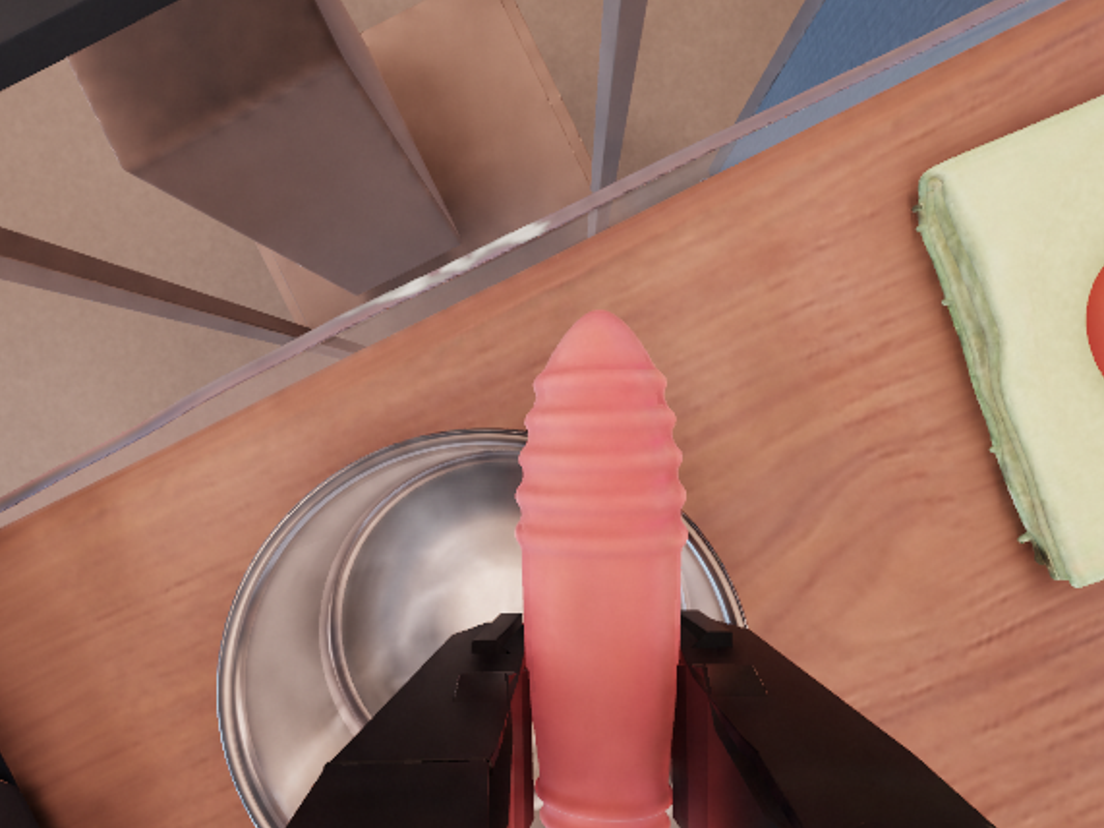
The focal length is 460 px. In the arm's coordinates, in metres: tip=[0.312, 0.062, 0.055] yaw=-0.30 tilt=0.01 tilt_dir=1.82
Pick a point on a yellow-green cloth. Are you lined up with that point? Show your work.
Yellow-green cloth: at (1012, 293)
Spot straight below the gripper: (588, 589)
Offset right in the picture: about 0.093 m
Offset up in the picture: about 0.069 m
Picture right, in the arm's axes = (cos(yaw), sin(yaw)) = (cos(-0.30), sin(-0.30)) = (0.955, -0.296)
Picture up, in the arm's axes = (-sin(yaw), cos(yaw)) = (0.296, 0.955)
Move = offset right * picture right + offset up * picture up = 0.093 * (0.955, -0.296) + 0.069 * (0.296, 0.955) = (0.109, 0.038) m
Goal = tip + move = (0.312, 0.062) + (0.109, 0.038) = (0.421, 0.100) m
Length of the move = sqrt(0.109^2 + 0.038^2) = 0.115 m
Lined up (within 0.02 m)? 0.115 >= 0.02, so no
